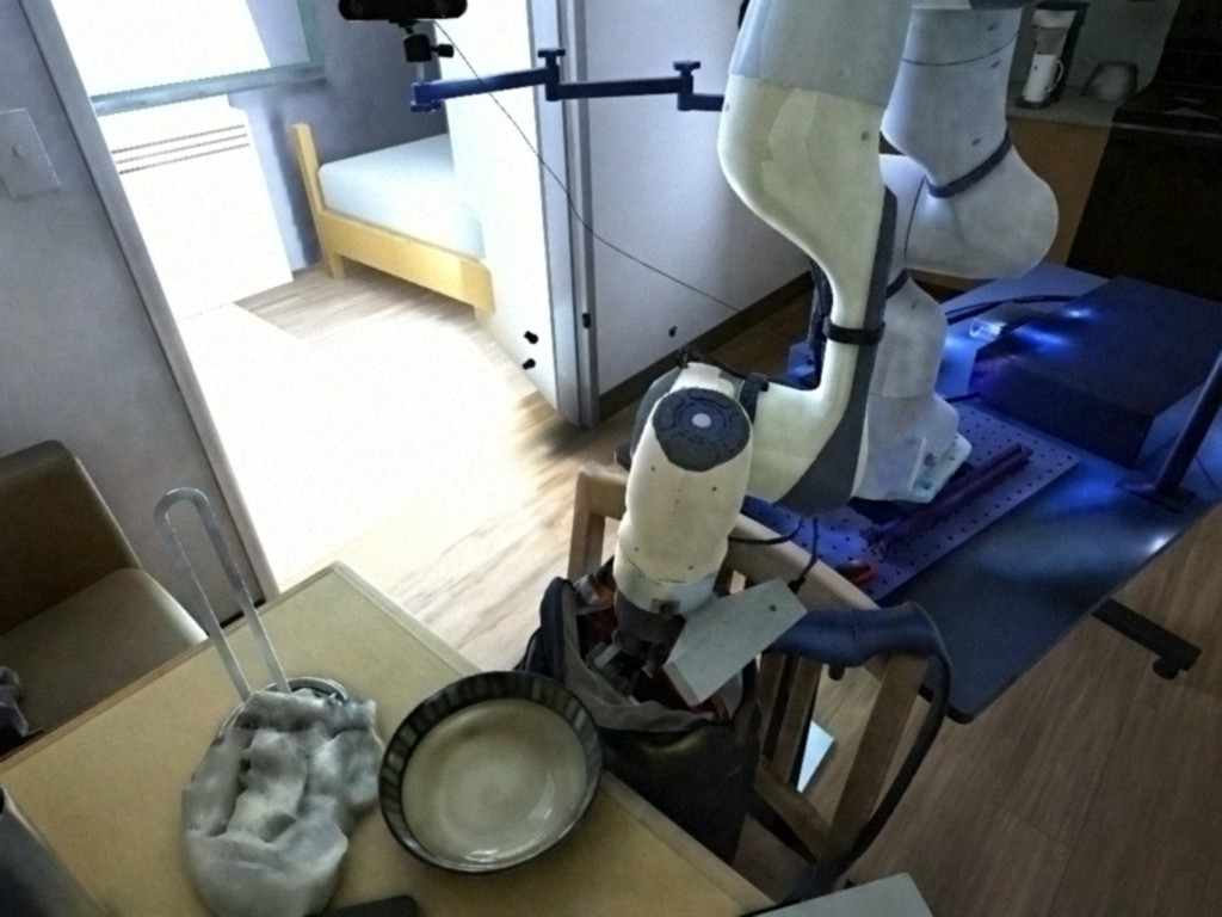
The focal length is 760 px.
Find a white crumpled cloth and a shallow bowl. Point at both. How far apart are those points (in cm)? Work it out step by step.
White crumpled cloth: at (247, 787), depth ≈ 65.7 cm
Shallow bowl: at (481, 757), depth ≈ 73.5 cm
Gap across the image ≈ 18.9 cm
Depth gap = 73.5 − 65.7 = 7.8 cm
Distance = √(gap across the image² + depth gap²) = √(18.9² + 7.8²) = 20.4 cm
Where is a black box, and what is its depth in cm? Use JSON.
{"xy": [1092, 391], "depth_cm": 107.8}
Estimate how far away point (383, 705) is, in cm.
79.8
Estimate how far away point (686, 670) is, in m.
0.58
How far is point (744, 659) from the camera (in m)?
0.61
